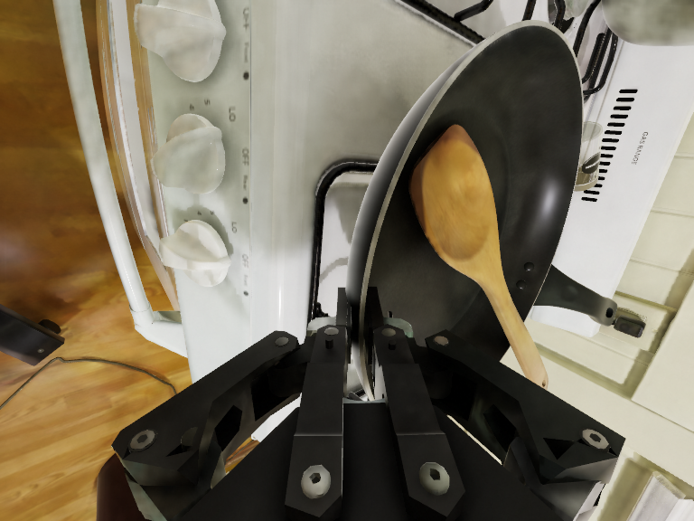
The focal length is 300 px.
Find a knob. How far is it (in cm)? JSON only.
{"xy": [174, 32], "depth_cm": 16.6}
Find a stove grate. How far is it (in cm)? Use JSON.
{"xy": [479, 6], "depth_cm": 21.7}
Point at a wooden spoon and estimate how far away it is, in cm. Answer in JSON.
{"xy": [466, 190], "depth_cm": 21.2}
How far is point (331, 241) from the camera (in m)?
0.257
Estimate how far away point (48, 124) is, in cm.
74.8
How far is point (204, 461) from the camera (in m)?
0.079
